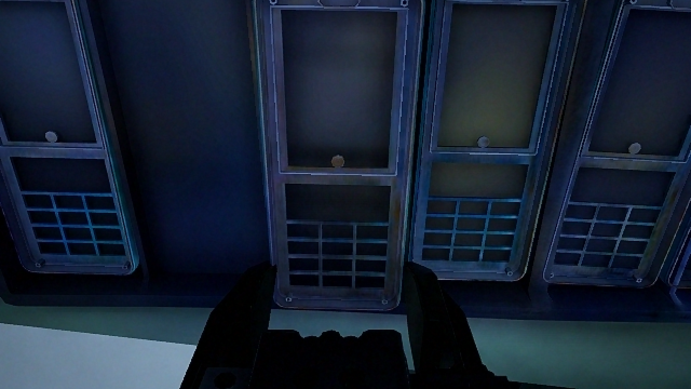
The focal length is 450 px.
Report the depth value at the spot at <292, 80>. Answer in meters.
It's about 0.184 m away.

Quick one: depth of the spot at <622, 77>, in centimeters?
Roughly 18.1 cm from the viewpoint.

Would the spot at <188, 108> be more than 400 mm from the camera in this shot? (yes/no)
no

